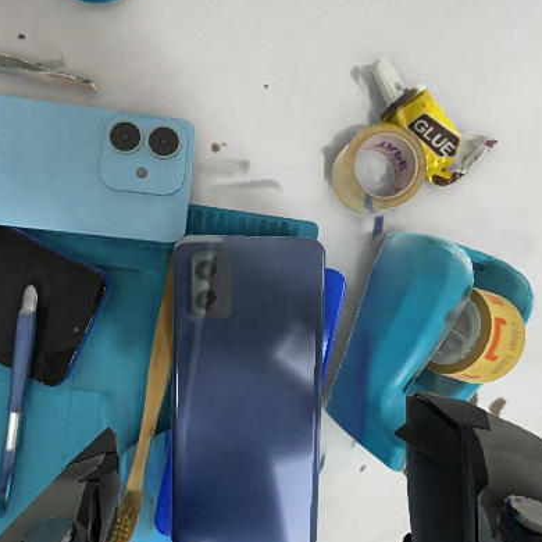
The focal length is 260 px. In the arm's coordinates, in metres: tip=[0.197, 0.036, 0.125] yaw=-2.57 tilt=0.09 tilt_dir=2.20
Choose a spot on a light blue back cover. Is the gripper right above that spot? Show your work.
Light blue back cover: at (43, 185)
Spot straight below the gripper: (251, 402)
Gap right in the picture ≈ -0.118 m
Gap up in the picture ≈ 0.114 m
Picture right, in the arm's axes = (cos(yaw), sin(yaw)) = (cos(-2.57), sin(-2.57)) = (-0.841, -0.541)
Picture up, in the arm's axes = (-sin(yaw), cos(yaw)) = (0.541, -0.841)
Move = gap right × picture right + gap up × picture up = -0.118 × (-0.841, -0.541) + 0.114 × (0.541, -0.841) = (0.161, -0.032) m
New position = tip + move = (0.197, 0.036) + (0.161, -0.032) = (0.358, 0.004) m
Distance to move = √(0.161² + (-0.032)²) = 0.164 m
Lined up (within 0.02 m)? 0.164 ≥ 0.02, so no
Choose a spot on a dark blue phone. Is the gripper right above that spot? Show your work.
Dark blue phone: at (231, 302)
Spot straight below the gripper: (251, 402)
Gap right in the picture ≈ -0.010 m
Gap up in the picture ≈ 0.051 m
Picture right, in the arm's axes = (cos(yaw), sin(yaw)) = (cos(-2.57), sin(-2.57)) = (-0.841, -0.541)
Picture up, in the arm's axes = (-sin(yaw), cos(yaw)) = (0.541, -0.841)
Move = gap right × picture right + gap up × picture up = -0.010 × (-0.841, -0.541) + 0.051 × (0.541, -0.841) = (0.036, -0.037) m
New position = tip + move = (0.197, 0.036) + (0.036, -0.037) = (0.233, -0.001) m
Distance to move = √(0.036² + (-0.037)²) = 0.052 m
Lined up (within 0.02 m)? 0.052 ≥ 0.02, so no
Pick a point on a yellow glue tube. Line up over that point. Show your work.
Yellow glue tube: at (445, 160)
Spot straight below the gripper: (251, 402)
Gap right in the picture ≈ 0.113 m
Gap up in the picture ≈ 0.129 m
Picture right, in the arm's axes = (cos(yaw), sin(yaw)) = (cos(-2.57), sin(-2.57)) = (-0.841, -0.541)
Picture up, in the arm's axes = (-sin(yaw), cos(yaw)) = (0.541, -0.841)
Move = gap right × picture right + gap up × picture up = 0.113 × (-0.841, -0.541) + 0.129 × (0.541, -0.841) = (-0.025, -0.170) m
New position = tip + move = (0.197, 0.036) + (-0.025, -0.170) = (0.172, -0.134) m
Distance to move = √((-0.025)² + (-0.170)²) = 0.172 m
Lined up before moving (within 0.02 m)? 0.172 ≥ 0.02, so no
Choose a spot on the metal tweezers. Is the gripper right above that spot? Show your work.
Metal tweezers: at (45, 74)
Spot straight below the gripper: (251, 402)
Gap right in the picture ≈ -0.117 m
Gap up in the picture ≈ 0.177 m
Picture right, in the arm's axes = (cos(yaw), sin(yaw)) = (cos(-2.57), sin(-2.57)) = (-0.841, -0.541)
Picture up, in the arm's axes = (-sin(yaw), cos(yaw)) = (0.541, -0.841)
Move = gap right × picture right + gap up × picture up = -0.117 × (-0.841, -0.541) + 0.177 × (0.541, -0.841) = (0.194, -0.086) m
New position = tip + move = (0.197, 0.036) + (0.194, -0.086) = (0.391, -0.050) m
Distance to move = √(0.194² + (-0.086)²) = 0.212 m
Lined up (within 0.02 m)? 0.212 ≥ 0.02, so no
